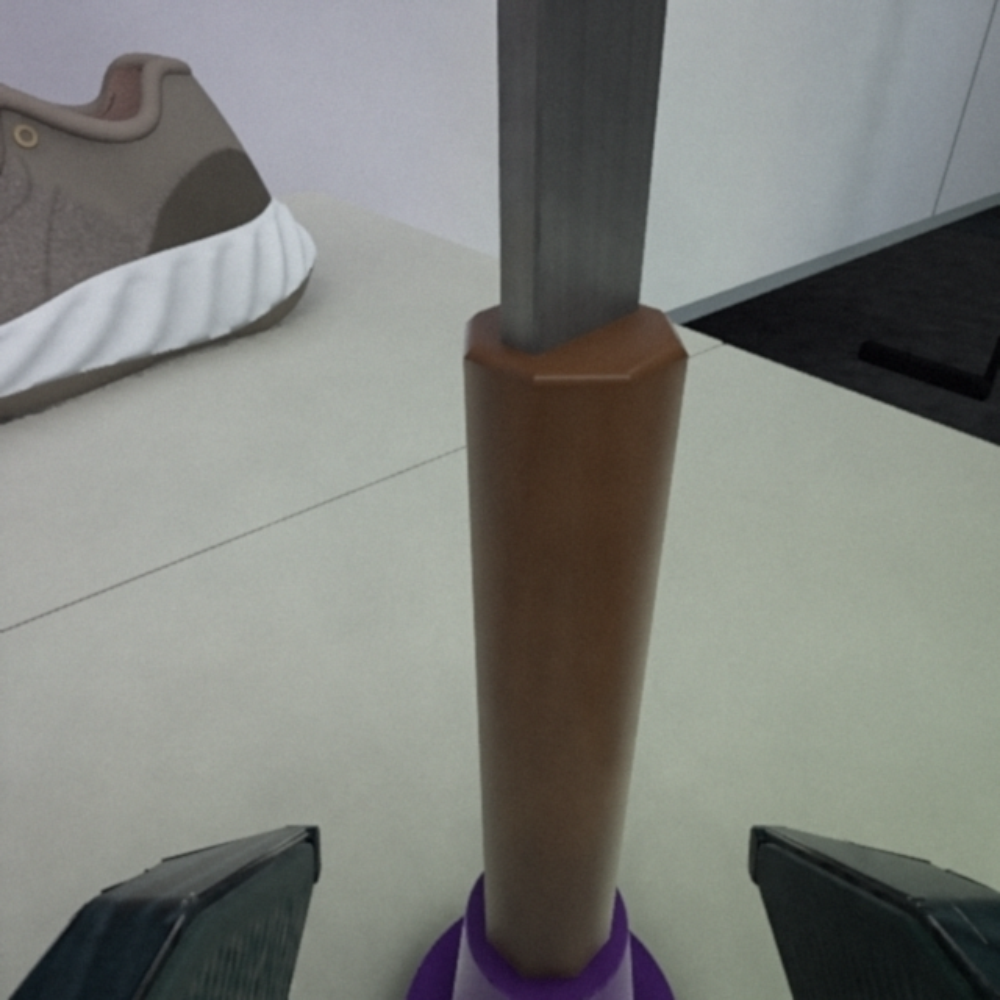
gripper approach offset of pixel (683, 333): 318mm.
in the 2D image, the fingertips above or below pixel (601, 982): Above.
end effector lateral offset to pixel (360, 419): Left 60mm.
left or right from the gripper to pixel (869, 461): Right.
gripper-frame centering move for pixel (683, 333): Right 88mm, up 70mm.
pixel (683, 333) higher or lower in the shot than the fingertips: Higher.
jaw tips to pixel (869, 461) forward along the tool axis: 207mm.
